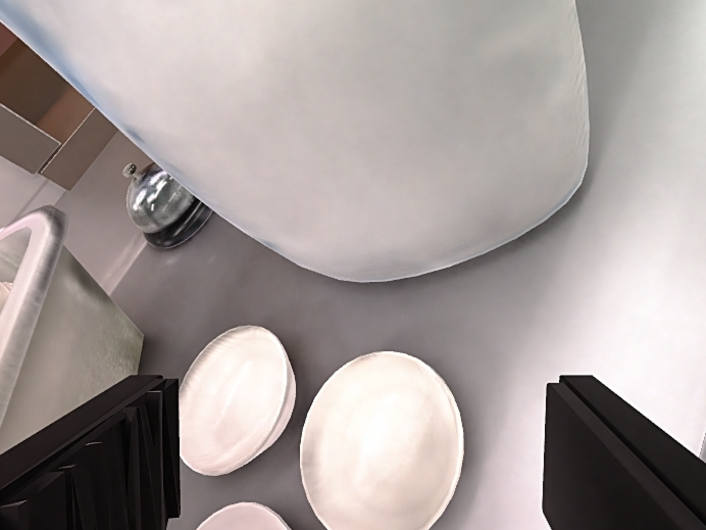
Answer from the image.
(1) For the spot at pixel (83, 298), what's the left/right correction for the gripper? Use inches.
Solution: 7.3 to the left
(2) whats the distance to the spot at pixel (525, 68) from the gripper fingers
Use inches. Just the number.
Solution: 5.1
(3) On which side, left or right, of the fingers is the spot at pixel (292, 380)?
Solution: left
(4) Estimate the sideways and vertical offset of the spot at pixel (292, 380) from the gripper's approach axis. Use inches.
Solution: 1.7 to the left, 1.6 down
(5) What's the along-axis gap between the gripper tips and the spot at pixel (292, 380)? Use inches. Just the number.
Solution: 5.1
